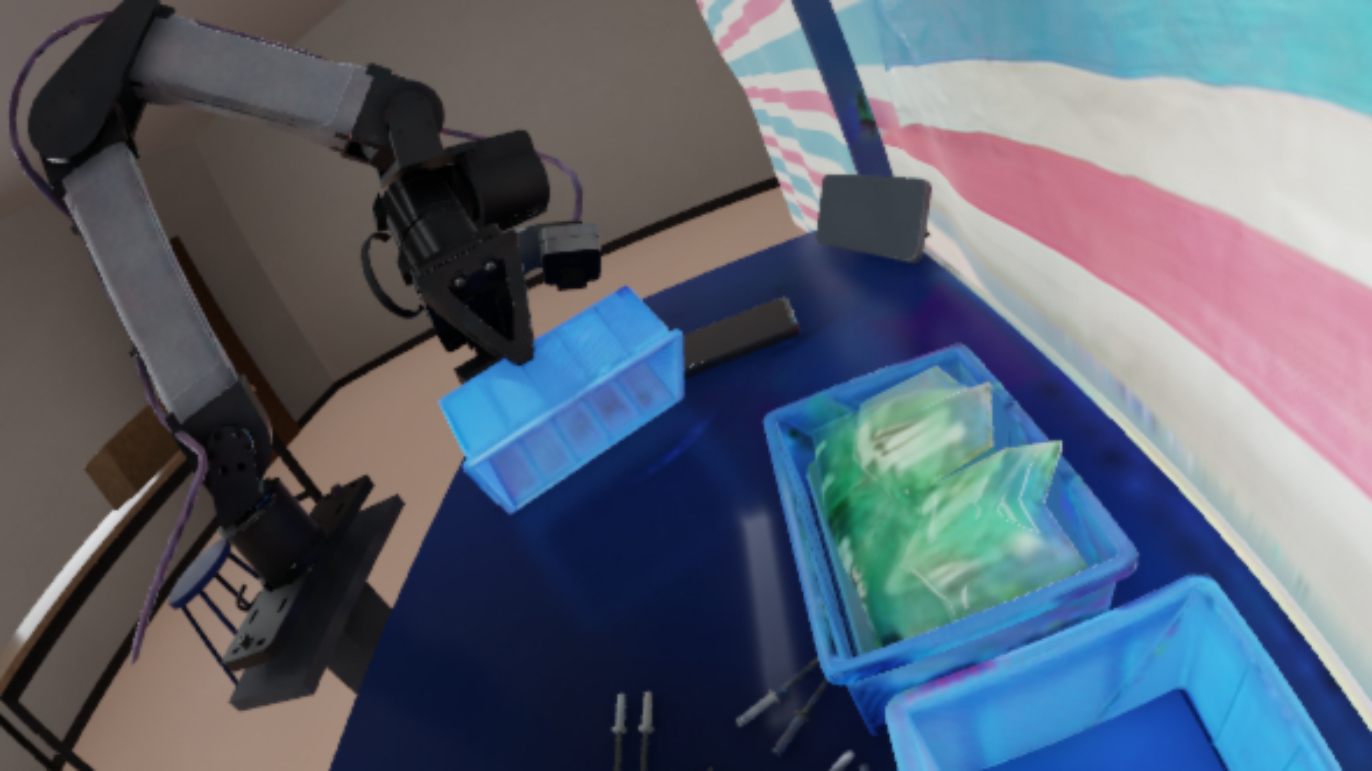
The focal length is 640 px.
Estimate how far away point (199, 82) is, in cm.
27.1
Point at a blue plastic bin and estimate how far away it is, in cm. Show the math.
Position in the image: (613, 376)
Edge pixels: (463, 464), (667, 328)
Apparent span = sqrt((667 - 463)**2 + (464 - 328)**2) = 245 px
Real span ~ 14.1 cm
Distance from the camera = focal length * real span / apparent span = 640 * 14.1 / 245 = 36.8 cm
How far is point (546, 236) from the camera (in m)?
0.41
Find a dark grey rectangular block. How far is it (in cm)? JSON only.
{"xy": [872, 213], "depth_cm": 51.6}
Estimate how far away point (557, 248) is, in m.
0.41
